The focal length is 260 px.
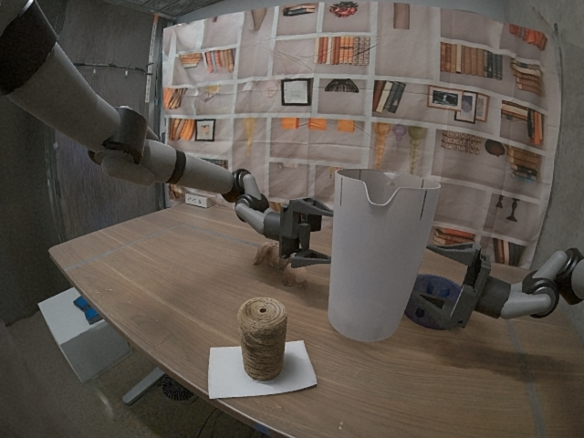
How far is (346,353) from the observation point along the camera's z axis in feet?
1.271

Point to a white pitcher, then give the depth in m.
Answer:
(395, 227), 0.311 m

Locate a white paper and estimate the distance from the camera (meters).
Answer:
(228, 370), 0.339 meters

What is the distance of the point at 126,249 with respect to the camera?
2.214ft

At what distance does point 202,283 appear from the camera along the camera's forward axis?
22.10 inches

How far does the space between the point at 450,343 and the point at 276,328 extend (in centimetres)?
34.2

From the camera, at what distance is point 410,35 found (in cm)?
65.1

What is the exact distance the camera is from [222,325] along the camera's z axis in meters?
0.437

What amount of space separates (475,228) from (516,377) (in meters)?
0.568

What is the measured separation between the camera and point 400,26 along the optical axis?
2.135 feet

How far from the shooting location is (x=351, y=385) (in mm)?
323

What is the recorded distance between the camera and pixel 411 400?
28.7cm

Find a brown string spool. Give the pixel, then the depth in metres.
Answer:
[263,344], 0.297 metres

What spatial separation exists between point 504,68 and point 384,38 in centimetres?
41.6

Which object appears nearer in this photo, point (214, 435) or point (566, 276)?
point (566, 276)

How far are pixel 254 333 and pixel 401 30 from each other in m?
0.924

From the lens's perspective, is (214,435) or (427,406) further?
(214,435)

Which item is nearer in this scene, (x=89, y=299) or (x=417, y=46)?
(x=89, y=299)

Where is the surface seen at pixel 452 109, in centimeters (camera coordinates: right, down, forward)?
(50.5, -34.4, 67.8)

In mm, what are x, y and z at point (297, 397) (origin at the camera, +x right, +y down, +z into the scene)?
(8, 243, 303)
